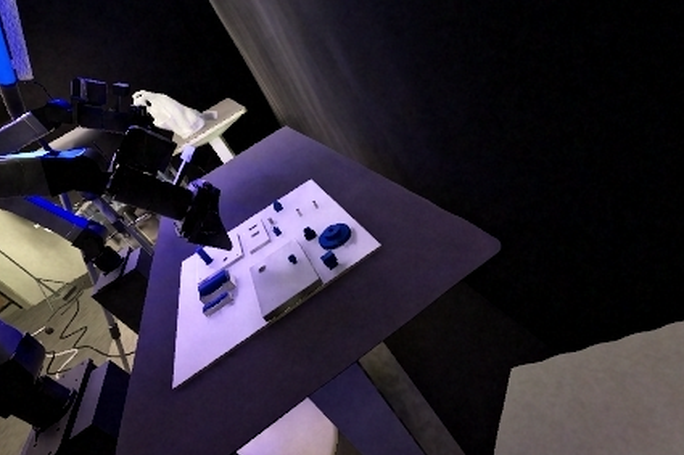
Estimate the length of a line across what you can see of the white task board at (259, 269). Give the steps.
True span ≈ 38.5 cm
Edges: (177, 327), (345, 211)
Span in pixels = √((345 − 177)² + (327 − 211)²) = 204 px
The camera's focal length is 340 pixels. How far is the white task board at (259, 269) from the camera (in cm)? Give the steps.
Distance = focal length × true span ÷ span in pixels = 340 × 38.5 ÷ 204 = 64.2 cm
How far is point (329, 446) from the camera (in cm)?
81.6
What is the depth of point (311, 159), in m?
1.009
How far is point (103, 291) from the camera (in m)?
0.943
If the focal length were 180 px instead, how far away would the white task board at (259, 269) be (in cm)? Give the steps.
Distance = focal length × true span ÷ span in pixels = 180 × 38.5 ÷ 204 = 34.0 cm
